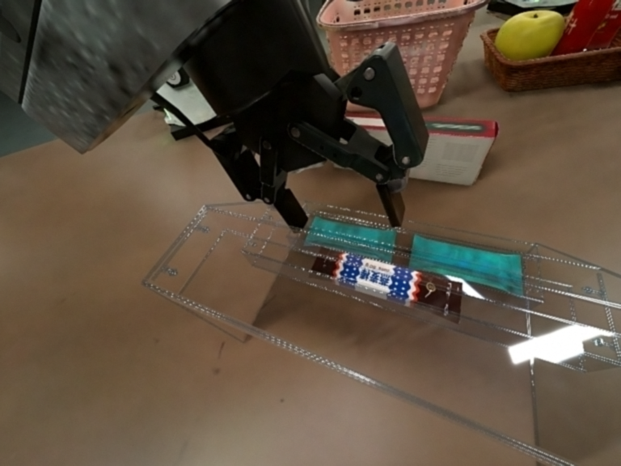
(1) Which is closer to where the photo was taken from, the spot at (196, 384) or the spot at (22, 7)?
Solution: the spot at (22, 7)
(2) Which is closer to where the photo was taken from, the spot at (489, 138) or the spot at (124, 148)?
Solution: the spot at (489, 138)
(3) Which is closer to where the photo was taken from, the spot at (350, 404) or the spot at (146, 292)?
Solution: the spot at (350, 404)
(4) Between the spot at (489, 138) and the spot at (146, 292), what's the distance (centimeters)?
Solution: approx. 54.2 centimeters
(5) depth from camera for the spot at (538, 128)
(in centimeters)
Solution: approx. 44.6 centimeters
(6) What's the length of the vector from the spot at (196, 384) to the spot at (124, 148) (centimeters)?
Solution: approx. 67.5 centimeters
(7) I'm wondering how far the spot at (350, 404) is from the spot at (538, 128). (in centimeters)
Solution: approx. 56.1 centimeters
